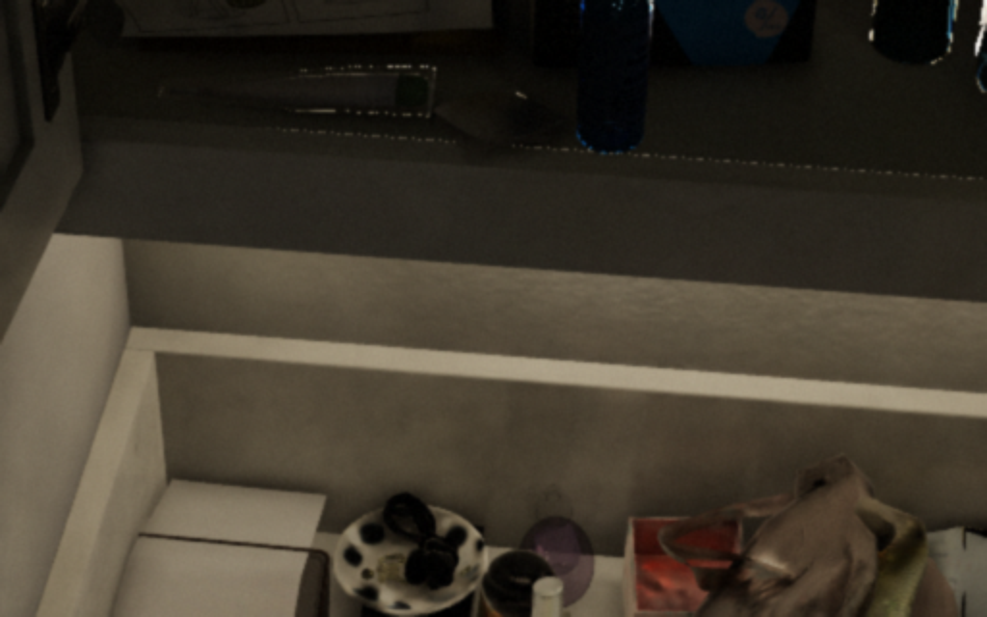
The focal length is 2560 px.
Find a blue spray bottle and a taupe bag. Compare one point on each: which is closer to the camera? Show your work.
Blue spray bottle: pixel (623, 99), depth ≈ 114.8 cm
Taupe bag: pixel (835, 567), depth ≈ 149.3 cm
Depths: 114.8 < 149.3
Closer: blue spray bottle
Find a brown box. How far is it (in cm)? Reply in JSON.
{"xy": [315, 587], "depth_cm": 164.4}
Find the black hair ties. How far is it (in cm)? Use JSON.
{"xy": [432, 554], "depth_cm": 164.3}
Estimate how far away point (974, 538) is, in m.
1.659
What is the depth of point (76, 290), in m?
1.502
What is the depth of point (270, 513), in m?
1.673
